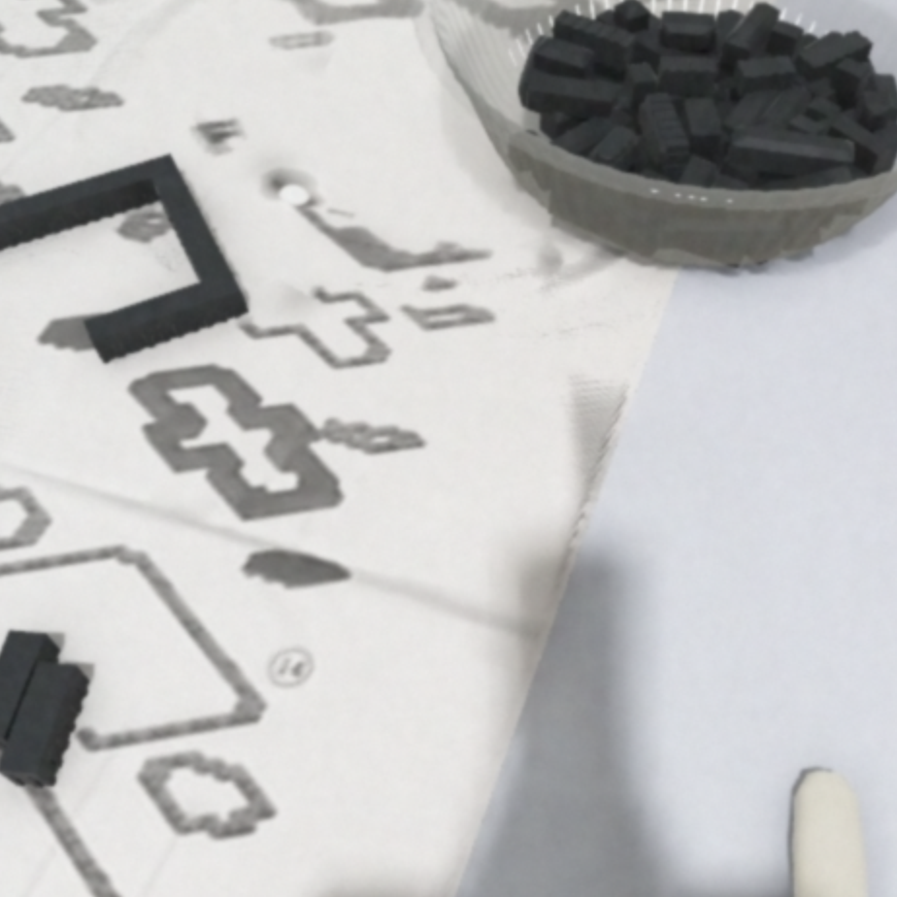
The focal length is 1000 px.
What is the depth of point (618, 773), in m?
0.188
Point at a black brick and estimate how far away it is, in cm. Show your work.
Location: (569, 99)
Endpoints: (526, 91), (613, 104)
Apparent size = sqrt((613 - 526)**2 + (104 - 91)**2) = 88 px
Actual size ~ 2.3 cm
Distance = focal length * actual size / apparent size = 1000 * 2.3 / 88 = 26.1 cm
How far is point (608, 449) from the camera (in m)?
0.226
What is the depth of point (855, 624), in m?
0.204
